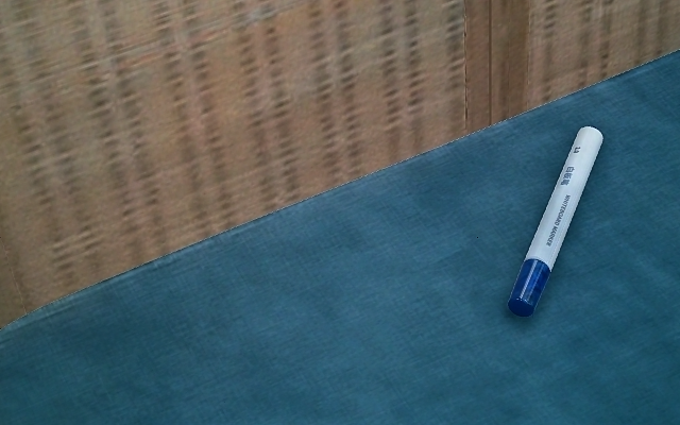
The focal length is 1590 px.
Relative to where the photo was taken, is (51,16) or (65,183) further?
(65,183)

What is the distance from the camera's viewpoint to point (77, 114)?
1.28m

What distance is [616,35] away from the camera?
1.50 meters

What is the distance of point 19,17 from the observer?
3.927ft

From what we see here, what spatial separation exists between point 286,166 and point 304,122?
49mm

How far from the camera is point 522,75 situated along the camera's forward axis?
147.8cm

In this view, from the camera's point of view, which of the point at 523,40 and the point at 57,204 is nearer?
the point at 57,204

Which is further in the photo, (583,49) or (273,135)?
(583,49)

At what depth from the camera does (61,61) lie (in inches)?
48.82

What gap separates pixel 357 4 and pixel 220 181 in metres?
0.20

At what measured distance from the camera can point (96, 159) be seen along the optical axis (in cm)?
132.3

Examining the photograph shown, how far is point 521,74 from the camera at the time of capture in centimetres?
147.7

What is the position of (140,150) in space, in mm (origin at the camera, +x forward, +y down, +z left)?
(1337, -52, 167)

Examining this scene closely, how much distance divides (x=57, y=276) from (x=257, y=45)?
27.7 cm

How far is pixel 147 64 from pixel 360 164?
0.27 m

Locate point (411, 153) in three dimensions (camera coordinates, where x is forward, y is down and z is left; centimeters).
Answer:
(148.6, -5.5, -6.7)

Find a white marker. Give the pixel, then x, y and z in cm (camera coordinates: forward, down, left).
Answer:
(570, 186), at (90.4, -1.5, -13.1)

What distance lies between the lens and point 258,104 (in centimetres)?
136.0
